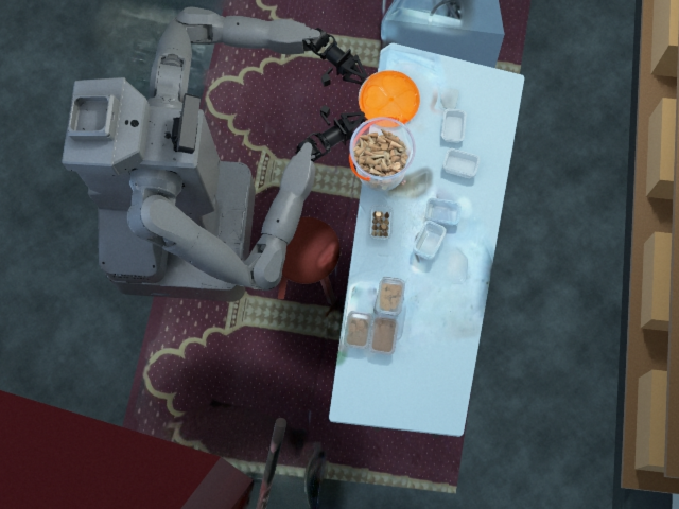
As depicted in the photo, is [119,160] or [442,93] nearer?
[119,160]

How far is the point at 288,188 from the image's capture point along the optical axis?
3394 millimetres

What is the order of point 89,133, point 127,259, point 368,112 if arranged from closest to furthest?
point 89,133, point 368,112, point 127,259

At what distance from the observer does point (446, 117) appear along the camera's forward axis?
3488 mm

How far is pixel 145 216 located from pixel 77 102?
379mm

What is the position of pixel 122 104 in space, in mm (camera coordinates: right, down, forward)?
(-624, -432, 3027)

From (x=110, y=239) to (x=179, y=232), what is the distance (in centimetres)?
66.7

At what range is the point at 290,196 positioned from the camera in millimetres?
3385

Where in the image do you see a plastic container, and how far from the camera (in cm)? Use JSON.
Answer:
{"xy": [453, 130], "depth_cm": 348.5}

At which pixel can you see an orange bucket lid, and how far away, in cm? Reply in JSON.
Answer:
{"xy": [386, 102], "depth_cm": 350.5}

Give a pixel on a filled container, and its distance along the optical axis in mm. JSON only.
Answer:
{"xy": [393, 285], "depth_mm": 3255}

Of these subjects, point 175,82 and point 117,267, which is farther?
point 117,267

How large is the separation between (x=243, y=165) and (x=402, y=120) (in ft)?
2.485

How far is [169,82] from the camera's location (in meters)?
3.207

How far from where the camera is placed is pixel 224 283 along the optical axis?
3842mm

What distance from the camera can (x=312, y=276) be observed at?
3732mm

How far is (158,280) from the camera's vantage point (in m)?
3.833

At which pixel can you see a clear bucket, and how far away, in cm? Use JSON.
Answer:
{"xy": [367, 178], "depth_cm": 325.5}

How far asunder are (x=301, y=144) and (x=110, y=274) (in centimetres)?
87.8

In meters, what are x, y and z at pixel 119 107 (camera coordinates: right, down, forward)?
(-0.632, -0.422, 3.020)

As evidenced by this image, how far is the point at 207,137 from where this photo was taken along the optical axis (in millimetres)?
3216
